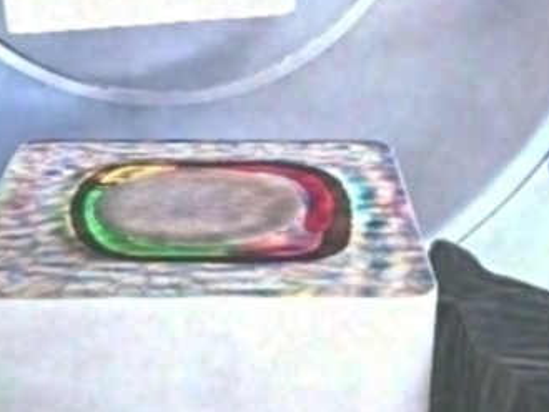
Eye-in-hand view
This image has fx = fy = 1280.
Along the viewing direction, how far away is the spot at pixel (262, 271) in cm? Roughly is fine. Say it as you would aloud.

ten centimetres

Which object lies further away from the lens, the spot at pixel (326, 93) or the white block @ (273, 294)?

the spot at pixel (326, 93)

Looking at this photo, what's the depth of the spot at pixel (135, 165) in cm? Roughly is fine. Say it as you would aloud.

twelve centimetres

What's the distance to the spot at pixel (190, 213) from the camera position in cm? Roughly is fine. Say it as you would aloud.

eleven centimetres

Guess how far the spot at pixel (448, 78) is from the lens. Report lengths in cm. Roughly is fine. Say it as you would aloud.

eighteen centimetres

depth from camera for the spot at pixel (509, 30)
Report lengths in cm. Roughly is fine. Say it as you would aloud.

eighteen centimetres

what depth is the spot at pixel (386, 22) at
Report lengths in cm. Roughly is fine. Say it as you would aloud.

twenty centimetres

